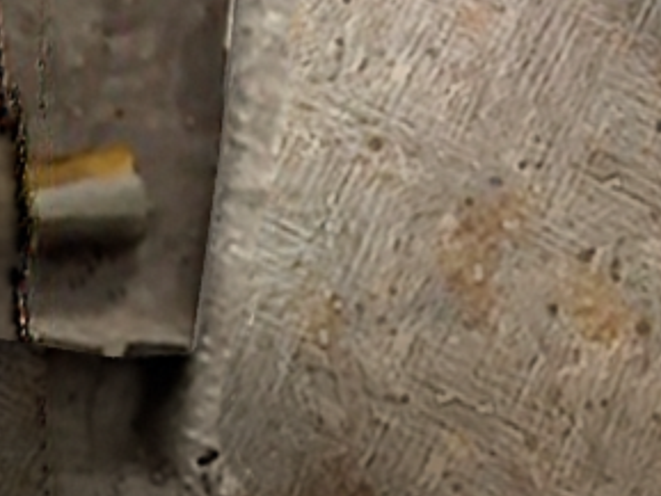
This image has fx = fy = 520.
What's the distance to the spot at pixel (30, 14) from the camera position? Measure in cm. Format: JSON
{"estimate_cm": 20.9}
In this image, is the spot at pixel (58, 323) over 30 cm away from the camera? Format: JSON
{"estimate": false}
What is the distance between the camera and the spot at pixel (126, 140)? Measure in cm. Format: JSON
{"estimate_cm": 21.4}
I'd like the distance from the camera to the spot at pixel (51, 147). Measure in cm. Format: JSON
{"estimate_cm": 21.0}
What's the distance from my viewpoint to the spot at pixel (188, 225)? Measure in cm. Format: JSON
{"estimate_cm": 21.6}
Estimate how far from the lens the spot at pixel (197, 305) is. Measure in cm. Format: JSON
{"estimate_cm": 21.7}
